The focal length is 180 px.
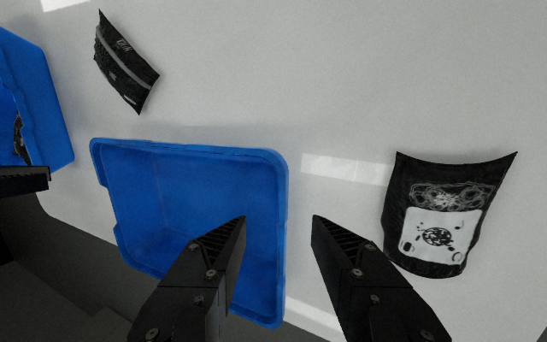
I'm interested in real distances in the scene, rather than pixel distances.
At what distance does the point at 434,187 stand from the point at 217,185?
279mm

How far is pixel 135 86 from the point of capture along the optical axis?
28.1 centimetres

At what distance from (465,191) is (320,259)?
161 mm

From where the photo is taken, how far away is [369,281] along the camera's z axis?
0.06 m

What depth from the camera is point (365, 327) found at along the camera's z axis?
5.4cm

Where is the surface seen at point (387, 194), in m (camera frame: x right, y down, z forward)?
(0.125, 0.026, 0.192)

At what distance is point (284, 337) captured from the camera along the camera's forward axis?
1.44 meters

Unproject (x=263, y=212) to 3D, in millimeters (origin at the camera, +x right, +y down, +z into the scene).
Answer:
(-15, 65, 276)

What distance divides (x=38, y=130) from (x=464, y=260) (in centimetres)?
74.0

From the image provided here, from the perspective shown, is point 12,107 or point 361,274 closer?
point 361,274

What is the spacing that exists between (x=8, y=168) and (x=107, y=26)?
0.24 m

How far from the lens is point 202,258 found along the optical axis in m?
0.08

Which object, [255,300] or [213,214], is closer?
[255,300]

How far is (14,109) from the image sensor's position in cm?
45.3

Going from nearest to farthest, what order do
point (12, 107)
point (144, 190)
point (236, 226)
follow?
point (236, 226), point (144, 190), point (12, 107)

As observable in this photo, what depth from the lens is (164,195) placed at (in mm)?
353

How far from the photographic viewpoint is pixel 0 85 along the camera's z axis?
1.413 feet

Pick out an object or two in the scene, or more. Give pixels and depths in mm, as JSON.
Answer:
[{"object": "black packet", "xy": [442, 215], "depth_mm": 168}]
